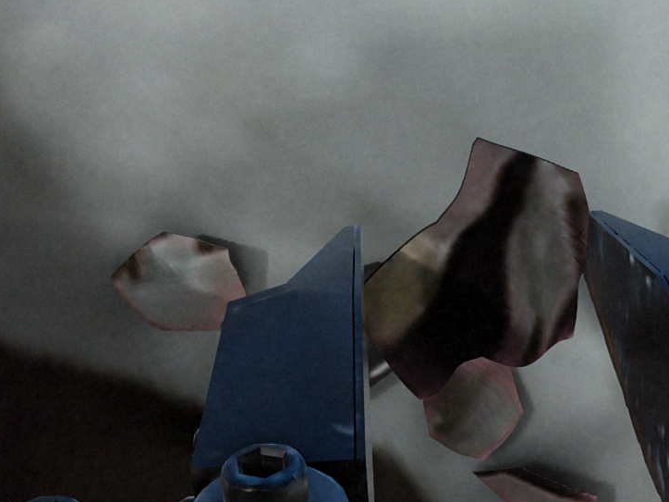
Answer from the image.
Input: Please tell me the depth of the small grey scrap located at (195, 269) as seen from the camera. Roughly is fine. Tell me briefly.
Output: It's roughly 8 inches from the lens.
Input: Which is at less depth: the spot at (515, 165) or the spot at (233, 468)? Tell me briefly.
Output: Closer: the spot at (233, 468)
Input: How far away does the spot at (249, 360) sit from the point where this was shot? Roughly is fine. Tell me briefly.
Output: It's about 4 inches away.
